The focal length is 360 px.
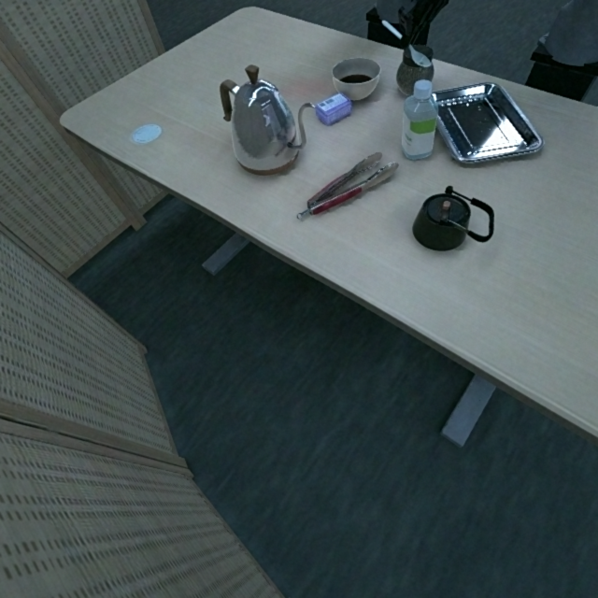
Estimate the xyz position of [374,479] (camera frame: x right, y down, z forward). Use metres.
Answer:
(0.230, 0.552, 1.098)

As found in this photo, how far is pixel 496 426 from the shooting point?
44.89 inches

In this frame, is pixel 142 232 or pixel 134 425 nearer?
pixel 134 425

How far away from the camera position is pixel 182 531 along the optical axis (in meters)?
0.739

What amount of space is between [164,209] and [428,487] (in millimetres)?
1625

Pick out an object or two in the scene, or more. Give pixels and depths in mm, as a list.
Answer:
- clear bottle (423,141): 736 mm
- silver metal tray (464,110): 842 mm
- black teapot (446,240): 624 mm
- silver kettle (257,124): 705 mm
- coffee bowl (363,73): 922 mm

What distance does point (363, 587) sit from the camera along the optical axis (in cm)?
97.1

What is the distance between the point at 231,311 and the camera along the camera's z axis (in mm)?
1452

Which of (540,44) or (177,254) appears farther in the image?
(177,254)

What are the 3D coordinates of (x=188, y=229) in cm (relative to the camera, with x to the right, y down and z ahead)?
(-52.6, -33.1, 170.7)

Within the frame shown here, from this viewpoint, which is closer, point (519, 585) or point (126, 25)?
point (519, 585)

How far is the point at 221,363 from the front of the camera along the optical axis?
1.343 metres

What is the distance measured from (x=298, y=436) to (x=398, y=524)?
37.9 cm

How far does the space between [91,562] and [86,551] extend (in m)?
0.015

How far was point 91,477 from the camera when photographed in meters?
0.601

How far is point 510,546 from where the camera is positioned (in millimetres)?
984

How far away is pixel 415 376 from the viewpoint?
1.247 m

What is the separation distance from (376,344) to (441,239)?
74.7 centimetres
